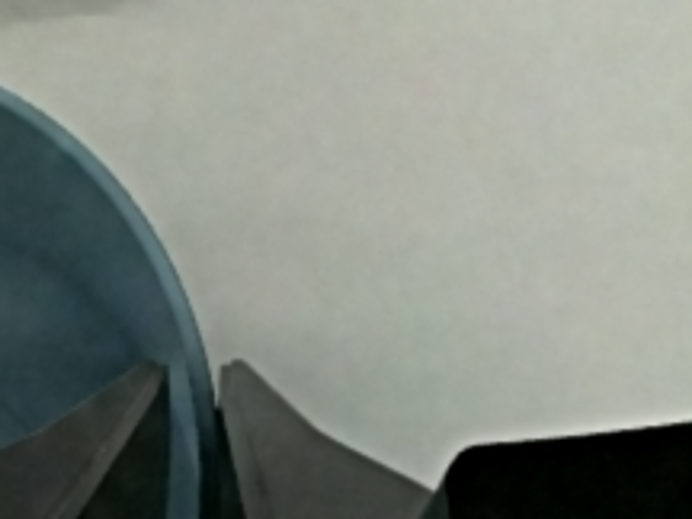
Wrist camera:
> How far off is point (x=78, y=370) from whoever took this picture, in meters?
Maybe 0.168 metres.
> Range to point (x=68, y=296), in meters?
Its depth is about 0.168 metres.
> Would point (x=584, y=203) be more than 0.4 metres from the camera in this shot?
nope
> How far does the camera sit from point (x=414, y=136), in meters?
Around 0.225 metres.
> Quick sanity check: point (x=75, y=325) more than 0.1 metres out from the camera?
yep
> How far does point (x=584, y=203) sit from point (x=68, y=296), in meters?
Roughly 0.103 metres in a straight line.
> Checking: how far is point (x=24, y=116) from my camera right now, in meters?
Somewhere near 0.126 metres.
